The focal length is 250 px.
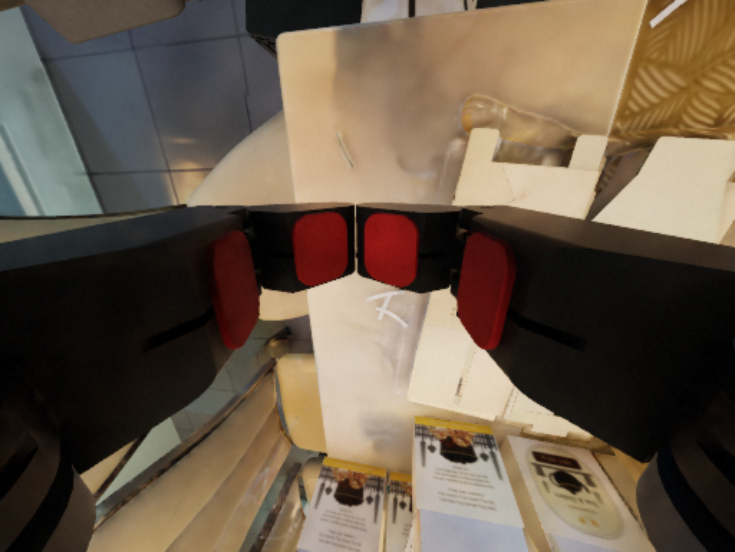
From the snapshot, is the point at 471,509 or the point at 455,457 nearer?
the point at 471,509

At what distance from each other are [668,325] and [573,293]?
1.4 cm

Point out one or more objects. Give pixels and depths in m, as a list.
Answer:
- cream cardboard packaging [477, 413]: 0.286 m
- clear plastic wrap [516, 122]: 0.191 m

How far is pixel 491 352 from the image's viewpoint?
0.075 meters

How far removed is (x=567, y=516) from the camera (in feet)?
0.819

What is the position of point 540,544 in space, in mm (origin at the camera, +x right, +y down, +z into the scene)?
(167, 258, 238)

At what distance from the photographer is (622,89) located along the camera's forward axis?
0.189 meters

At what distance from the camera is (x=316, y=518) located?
331 mm

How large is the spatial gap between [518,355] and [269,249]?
103 millimetres

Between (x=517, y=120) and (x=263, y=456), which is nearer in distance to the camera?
(x=517, y=120)

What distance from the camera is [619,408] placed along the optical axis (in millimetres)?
51

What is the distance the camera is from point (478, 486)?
0.264 metres

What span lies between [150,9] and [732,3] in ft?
1.390

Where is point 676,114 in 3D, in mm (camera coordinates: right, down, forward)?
(237, -124, 189)

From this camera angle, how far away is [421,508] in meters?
0.246

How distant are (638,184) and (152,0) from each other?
0.399 metres

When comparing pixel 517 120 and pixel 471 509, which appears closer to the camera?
pixel 517 120

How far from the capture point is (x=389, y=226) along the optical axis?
0.113 meters
